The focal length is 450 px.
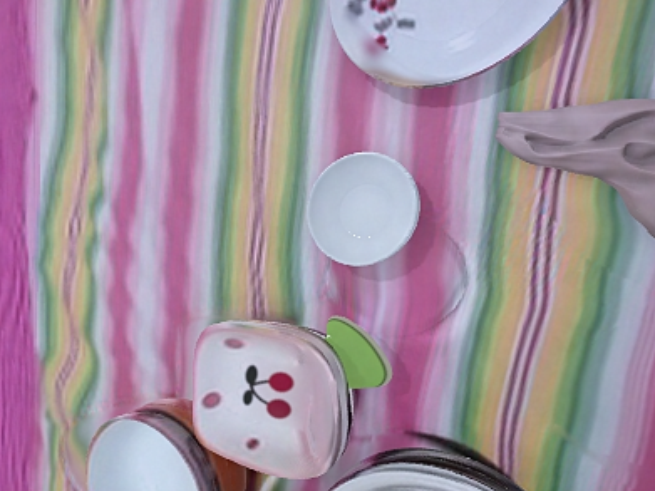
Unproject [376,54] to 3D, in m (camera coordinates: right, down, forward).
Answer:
(0.025, -0.131, 0.343)

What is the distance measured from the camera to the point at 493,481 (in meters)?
0.292

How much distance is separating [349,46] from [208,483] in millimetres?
338

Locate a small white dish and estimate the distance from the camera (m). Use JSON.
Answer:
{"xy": [349, 220], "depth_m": 0.346}

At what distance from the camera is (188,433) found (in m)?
0.326

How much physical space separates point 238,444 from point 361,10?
330 mm

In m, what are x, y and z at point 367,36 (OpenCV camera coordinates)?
(0.020, -0.146, 0.347)

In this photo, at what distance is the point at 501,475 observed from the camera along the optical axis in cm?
30.5

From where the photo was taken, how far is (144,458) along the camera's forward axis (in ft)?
1.230

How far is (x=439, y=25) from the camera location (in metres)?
0.337

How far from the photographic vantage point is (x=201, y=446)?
0.323 m

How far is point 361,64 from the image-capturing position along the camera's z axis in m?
0.337

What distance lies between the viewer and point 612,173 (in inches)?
11.60
